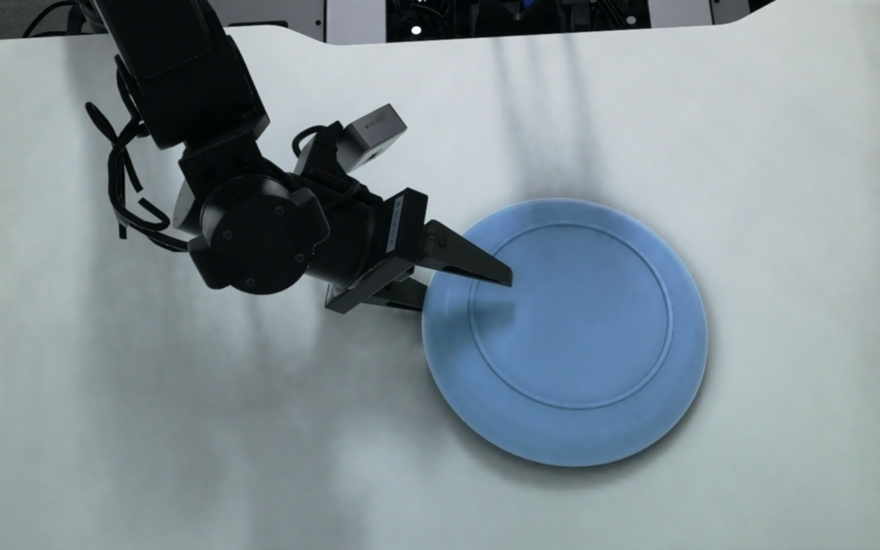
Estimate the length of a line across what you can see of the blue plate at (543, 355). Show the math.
Physical size ≈ 18.8 cm
Opposite edges: (486, 439), (645, 226)
Apparent size = √((645 − 486)² + (439 − 226)²) = 266 px
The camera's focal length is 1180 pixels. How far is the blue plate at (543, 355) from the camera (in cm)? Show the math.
Distance = focal length × physical size ÷ apparent size = 1180 × 18.8 ÷ 266 = 83.4 cm
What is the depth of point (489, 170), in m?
0.882
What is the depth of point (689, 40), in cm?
92.5
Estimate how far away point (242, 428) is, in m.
0.802
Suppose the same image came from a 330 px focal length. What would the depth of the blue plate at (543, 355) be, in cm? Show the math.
Distance = focal length × physical size ÷ apparent size = 330 × 18.8 ÷ 266 = 23.3 cm
